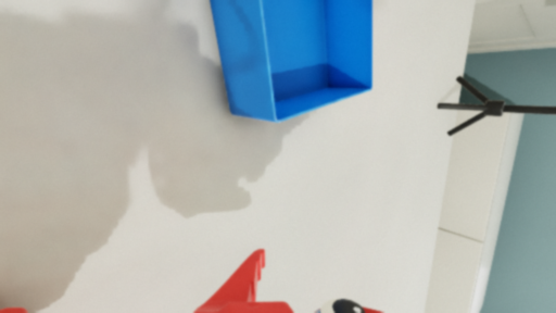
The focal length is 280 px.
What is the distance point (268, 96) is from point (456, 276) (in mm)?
1327

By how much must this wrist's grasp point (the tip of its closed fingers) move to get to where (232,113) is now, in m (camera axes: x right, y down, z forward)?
(-0.037, -0.089, 0.002)

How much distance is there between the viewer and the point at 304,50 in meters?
0.22

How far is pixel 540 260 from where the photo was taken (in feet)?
4.20

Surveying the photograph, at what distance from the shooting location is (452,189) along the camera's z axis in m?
1.10

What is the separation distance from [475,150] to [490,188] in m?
0.15

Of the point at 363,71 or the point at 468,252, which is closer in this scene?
the point at 363,71

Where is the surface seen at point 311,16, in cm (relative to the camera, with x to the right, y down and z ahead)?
(2.6, -10.9, 21.5)

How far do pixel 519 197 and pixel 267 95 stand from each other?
165.0 centimetres

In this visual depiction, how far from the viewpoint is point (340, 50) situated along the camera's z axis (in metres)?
0.23

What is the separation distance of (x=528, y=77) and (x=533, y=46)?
0.17m

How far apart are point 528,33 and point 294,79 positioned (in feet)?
4.10

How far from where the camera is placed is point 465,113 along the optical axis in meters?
1.04

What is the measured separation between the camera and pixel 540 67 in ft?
3.97

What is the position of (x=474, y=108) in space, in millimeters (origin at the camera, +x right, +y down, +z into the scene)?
(323, -80, 454)

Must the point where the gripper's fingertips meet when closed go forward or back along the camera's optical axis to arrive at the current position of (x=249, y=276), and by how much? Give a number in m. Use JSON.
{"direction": "back", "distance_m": 0.036}

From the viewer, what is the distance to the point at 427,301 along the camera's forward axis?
4.004 ft

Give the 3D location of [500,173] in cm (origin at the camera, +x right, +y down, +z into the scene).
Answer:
(81.8, 6.2, 101.7)

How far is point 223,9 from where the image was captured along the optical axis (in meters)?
0.15

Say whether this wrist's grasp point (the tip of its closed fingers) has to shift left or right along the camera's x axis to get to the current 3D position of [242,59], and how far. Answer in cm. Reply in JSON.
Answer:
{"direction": "left", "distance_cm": 2.8}

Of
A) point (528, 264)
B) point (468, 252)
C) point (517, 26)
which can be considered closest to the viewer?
point (517, 26)

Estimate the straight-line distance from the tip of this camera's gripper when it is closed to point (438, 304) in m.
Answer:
1.35

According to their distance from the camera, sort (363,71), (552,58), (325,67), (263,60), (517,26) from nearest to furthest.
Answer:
(263,60) → (363,71) → (325,67) → (517,26) → (552,58)

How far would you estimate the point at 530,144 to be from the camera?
4.135 ft

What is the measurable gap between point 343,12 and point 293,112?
4.15 inches

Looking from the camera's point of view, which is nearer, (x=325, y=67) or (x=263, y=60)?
(x=263, y=60)

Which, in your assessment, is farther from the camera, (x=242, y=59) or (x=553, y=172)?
(x=553, y=172)
